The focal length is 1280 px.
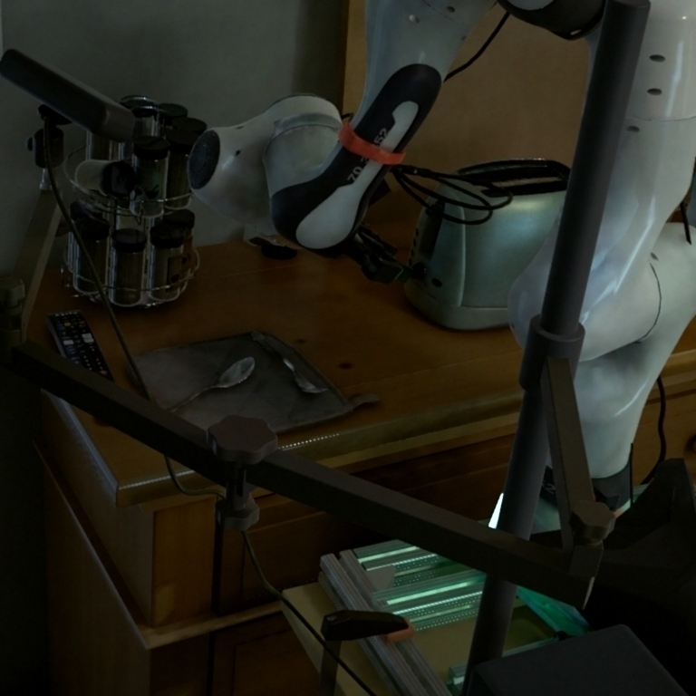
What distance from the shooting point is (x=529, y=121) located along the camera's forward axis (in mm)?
1914

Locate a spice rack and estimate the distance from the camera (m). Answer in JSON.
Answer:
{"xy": [162, 200], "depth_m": 1.555}

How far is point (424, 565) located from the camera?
145.4 centimetres

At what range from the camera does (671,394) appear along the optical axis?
1818mm

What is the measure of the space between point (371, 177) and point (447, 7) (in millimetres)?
196

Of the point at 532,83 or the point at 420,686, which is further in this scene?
the point at 532,83

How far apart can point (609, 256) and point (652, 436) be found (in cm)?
68.4

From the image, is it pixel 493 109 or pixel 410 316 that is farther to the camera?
pixel 493 109

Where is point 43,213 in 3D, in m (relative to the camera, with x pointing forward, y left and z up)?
(1.148, 0.273, 0.121)

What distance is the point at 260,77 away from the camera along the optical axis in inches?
69.93

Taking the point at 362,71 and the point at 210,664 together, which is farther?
the point at 362,71

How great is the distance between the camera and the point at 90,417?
1450 millimetres

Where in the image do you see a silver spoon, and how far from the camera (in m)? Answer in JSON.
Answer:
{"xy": [227, 380], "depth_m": 1.523}

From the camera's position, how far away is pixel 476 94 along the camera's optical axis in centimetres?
184.4

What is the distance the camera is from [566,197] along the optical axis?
3.073ft

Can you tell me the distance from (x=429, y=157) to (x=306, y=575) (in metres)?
0.64

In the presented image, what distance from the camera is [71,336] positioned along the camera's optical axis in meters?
1.55

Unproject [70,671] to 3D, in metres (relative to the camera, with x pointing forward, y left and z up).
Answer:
(1.960, 0.425, -0.495)

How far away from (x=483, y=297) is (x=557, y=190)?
0.19 m
